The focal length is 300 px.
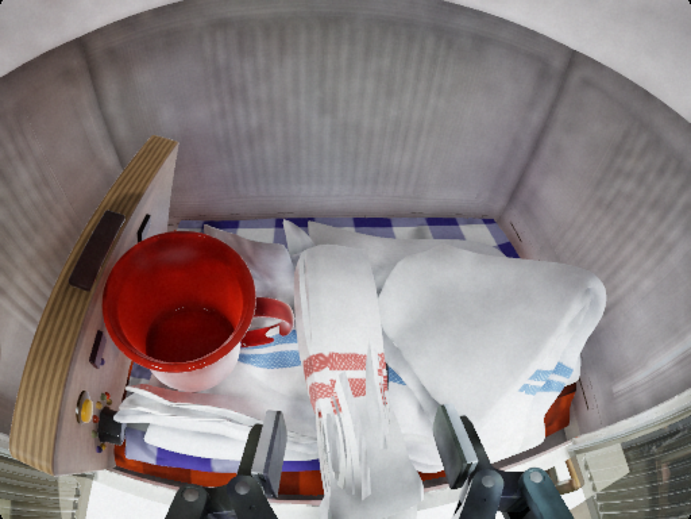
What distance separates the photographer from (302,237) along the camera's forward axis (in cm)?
21.6

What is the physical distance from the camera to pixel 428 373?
162mm

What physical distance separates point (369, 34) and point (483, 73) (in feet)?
0.36

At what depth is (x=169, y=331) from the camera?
7.92 inches

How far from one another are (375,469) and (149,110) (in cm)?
32.7

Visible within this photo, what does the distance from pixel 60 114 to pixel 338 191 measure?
0.29m

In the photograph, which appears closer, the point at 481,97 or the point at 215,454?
the point at 215,454

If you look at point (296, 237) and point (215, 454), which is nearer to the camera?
point (215, 454)

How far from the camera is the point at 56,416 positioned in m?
0.07

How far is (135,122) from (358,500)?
0.34 m

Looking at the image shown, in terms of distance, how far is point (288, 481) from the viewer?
0.17 m

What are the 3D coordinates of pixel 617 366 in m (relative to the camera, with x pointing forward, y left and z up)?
(0.161, -0.227, -0.089)

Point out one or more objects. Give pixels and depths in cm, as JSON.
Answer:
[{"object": "white tea towel", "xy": [328, 320], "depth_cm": 16.1}]

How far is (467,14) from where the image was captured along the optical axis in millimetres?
163

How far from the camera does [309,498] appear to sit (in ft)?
0.56

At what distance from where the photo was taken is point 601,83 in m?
0.15

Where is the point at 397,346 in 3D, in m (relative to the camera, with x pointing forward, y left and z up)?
(0.193, -0.035, -0.059)
